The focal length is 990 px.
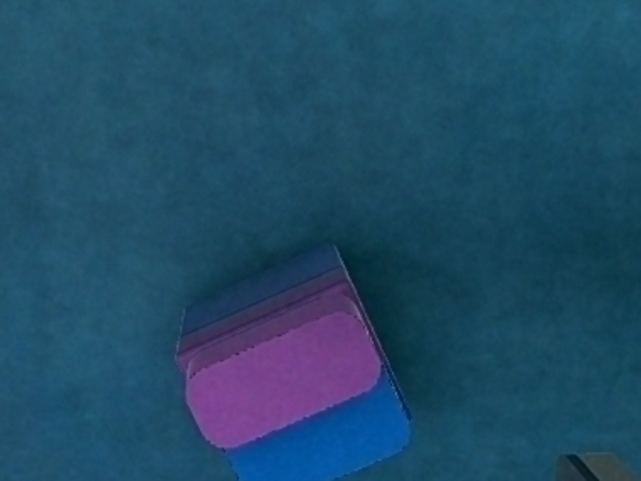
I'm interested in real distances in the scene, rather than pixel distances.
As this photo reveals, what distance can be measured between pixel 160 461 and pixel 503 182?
178mm

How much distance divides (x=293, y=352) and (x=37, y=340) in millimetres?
128

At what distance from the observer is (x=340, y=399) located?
31.9cm

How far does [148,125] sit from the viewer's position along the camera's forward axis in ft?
1.22

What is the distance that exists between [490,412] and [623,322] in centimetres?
6.3

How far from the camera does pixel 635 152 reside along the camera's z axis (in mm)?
390

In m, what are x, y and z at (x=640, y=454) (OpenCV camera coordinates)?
(0.130, 0.088, 0.419)

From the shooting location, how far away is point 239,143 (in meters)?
0.38

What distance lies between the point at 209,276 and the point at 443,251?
3.63 inches

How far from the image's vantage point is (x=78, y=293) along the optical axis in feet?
1.26

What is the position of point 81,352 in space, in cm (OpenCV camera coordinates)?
(-9.6, 4.5, 39.0)

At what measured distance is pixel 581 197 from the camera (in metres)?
0.39

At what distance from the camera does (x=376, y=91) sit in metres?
0.38

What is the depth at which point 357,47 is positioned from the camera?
0.37m
